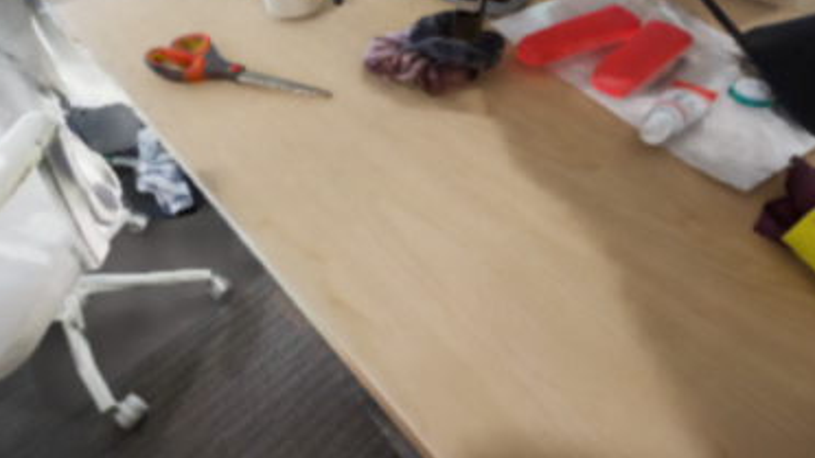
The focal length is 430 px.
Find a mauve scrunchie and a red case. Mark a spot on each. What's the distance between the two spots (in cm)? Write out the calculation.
Mauve scrunchie: pixel (384, 64), depth ≈ 40.4 cm
Red case: pixel (577, 40), depth ≈ 39.4 cm
Gap across the image ≈ 17.7 cm
Depth gap = 40.4 - 39.4 = 1.0 cm
Total distance = sqrt(gap across the image^2 + depth gap^2) = sqrt(17.7^2 + 1.0^2) = 17.7 cm
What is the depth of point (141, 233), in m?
1.28
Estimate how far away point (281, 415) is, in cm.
92.6
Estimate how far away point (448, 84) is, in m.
0.39
